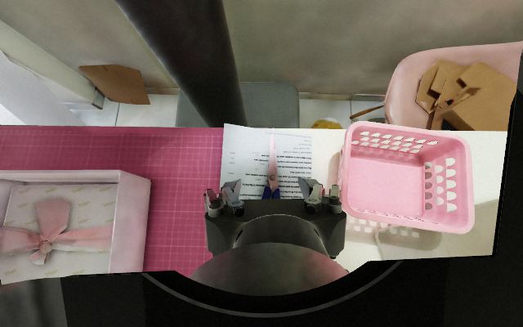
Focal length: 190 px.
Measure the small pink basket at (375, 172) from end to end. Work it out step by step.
True size ≈ 16.4 cm
Endpoints: (339, 167), (473, 186)
Size in pixels = sqrt((473 - 339)^2 + (186 - 167)^2) = 135 px
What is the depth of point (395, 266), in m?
0.014
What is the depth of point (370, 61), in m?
0.833
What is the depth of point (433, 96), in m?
0.632
